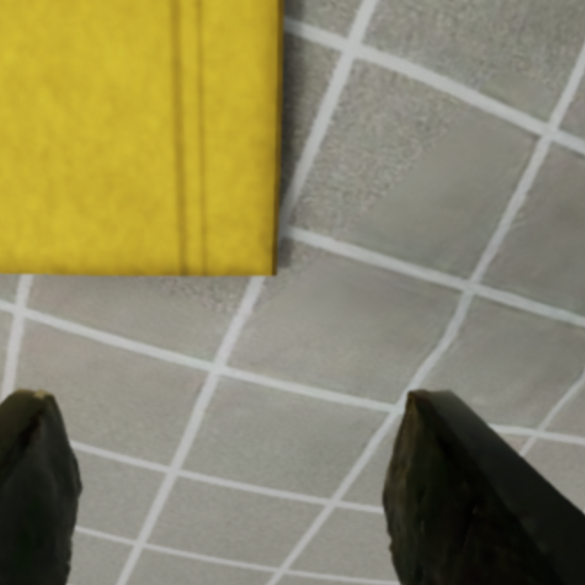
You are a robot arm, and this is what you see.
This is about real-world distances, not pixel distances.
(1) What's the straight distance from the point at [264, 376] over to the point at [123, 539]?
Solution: 8.1 centimeters
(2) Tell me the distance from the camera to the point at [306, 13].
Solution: 10.5 centimeters
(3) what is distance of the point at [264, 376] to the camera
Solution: 14.8 centimeters
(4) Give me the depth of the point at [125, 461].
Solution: 16.1 centimeters
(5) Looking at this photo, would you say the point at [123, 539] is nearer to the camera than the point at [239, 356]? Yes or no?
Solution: no
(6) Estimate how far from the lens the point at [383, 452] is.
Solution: 16.7 centimeters
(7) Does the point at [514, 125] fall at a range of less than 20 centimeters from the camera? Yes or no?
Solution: yes
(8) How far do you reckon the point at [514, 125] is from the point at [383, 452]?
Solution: 9.3 centimeters
